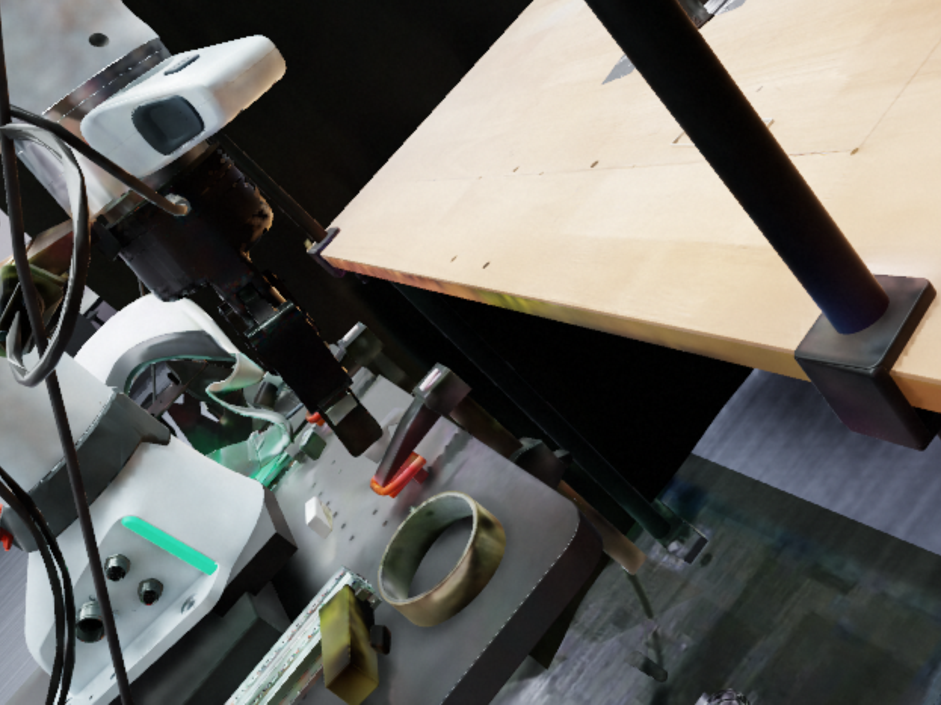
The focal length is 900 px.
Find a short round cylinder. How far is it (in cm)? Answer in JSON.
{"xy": [446, 597], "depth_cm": 52.1}
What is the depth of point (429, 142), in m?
1.315
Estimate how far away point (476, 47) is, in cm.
151.3
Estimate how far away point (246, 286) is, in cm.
44.2
